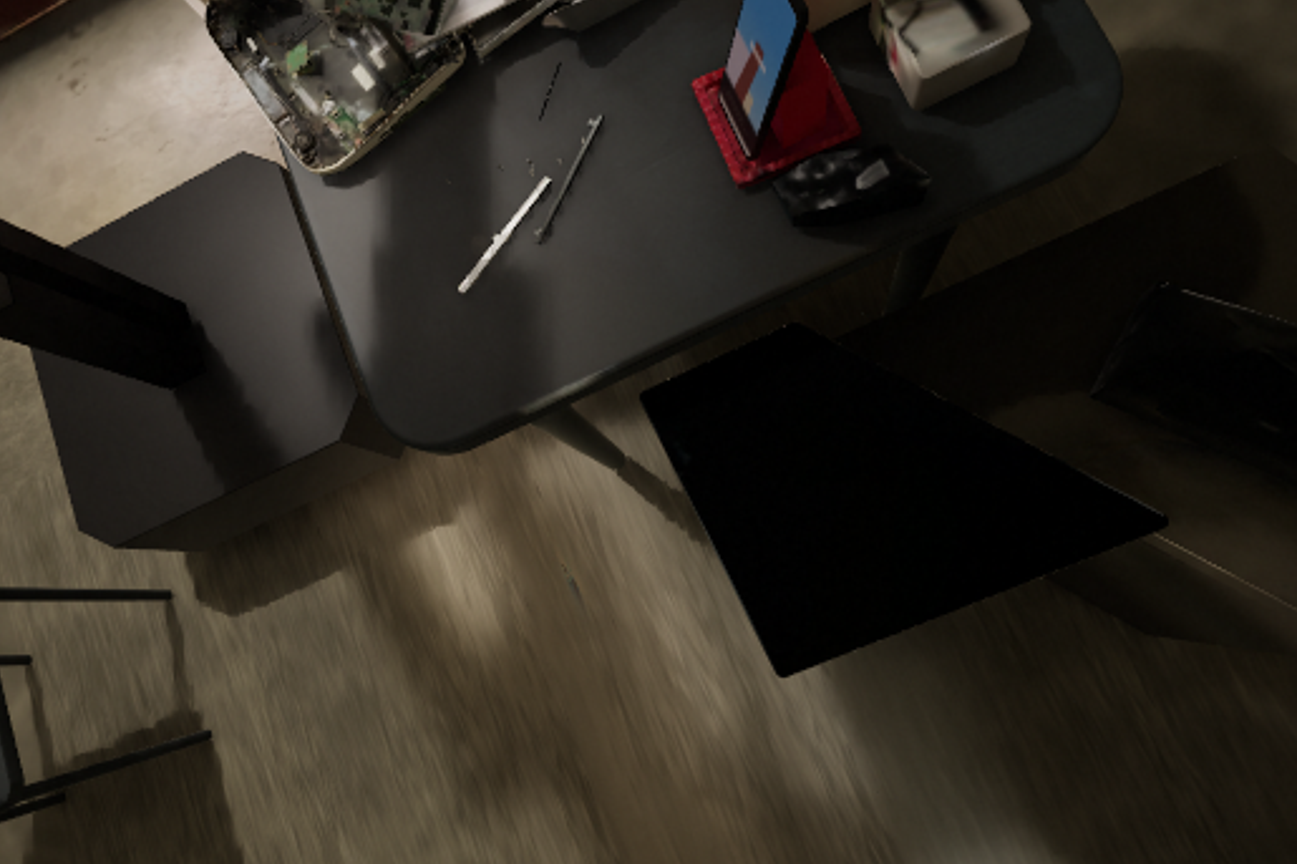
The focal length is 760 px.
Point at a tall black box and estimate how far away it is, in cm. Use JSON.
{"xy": [814, 434], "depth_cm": 73.4}
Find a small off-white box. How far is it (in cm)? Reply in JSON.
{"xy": [930, 23], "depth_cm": 65.4}
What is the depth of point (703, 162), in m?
0.727
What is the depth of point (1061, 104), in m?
0.670
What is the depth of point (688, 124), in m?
0.735
